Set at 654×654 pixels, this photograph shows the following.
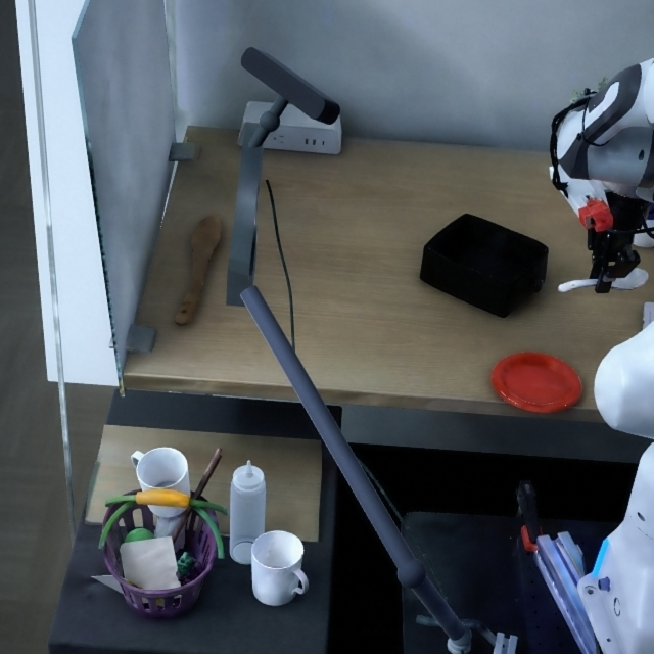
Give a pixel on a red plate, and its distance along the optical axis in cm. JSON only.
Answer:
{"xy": [530, 388], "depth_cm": 207.9}

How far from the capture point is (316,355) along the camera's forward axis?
2.120 meters

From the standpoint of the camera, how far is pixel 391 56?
2.568 m

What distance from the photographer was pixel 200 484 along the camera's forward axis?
6.733 ft

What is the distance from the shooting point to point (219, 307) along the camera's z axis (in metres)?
2.201

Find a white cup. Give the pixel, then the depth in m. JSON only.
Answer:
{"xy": [166, 465], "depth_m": 2.042}

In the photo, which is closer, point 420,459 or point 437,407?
point 437,407

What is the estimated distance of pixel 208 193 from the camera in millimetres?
2459

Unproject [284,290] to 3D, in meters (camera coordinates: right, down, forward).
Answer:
(-0.068, -0.058, 2.245)

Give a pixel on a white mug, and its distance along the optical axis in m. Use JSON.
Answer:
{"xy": [281, 556], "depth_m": 2.041}

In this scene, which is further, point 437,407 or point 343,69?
point 343,69

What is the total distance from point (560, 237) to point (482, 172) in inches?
9.24

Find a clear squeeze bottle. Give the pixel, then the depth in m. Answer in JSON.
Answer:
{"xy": [243, 529], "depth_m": 2.023}

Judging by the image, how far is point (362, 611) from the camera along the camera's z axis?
2.764m

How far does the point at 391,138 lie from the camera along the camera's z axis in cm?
267.2

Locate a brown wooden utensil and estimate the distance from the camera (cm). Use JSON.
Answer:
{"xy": [201, 237], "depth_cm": 233.0}

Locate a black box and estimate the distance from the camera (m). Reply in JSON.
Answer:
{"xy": [492, 269], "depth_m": 2.306}

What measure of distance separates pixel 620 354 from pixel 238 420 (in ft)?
3.046

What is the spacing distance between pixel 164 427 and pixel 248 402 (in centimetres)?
15.5

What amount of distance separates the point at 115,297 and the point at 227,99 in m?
0.743

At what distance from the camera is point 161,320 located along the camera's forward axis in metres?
2.167

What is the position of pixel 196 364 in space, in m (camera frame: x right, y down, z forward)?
(-0.195, 0.056, 2.087)

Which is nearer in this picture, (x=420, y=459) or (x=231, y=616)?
(x=231, y=616)
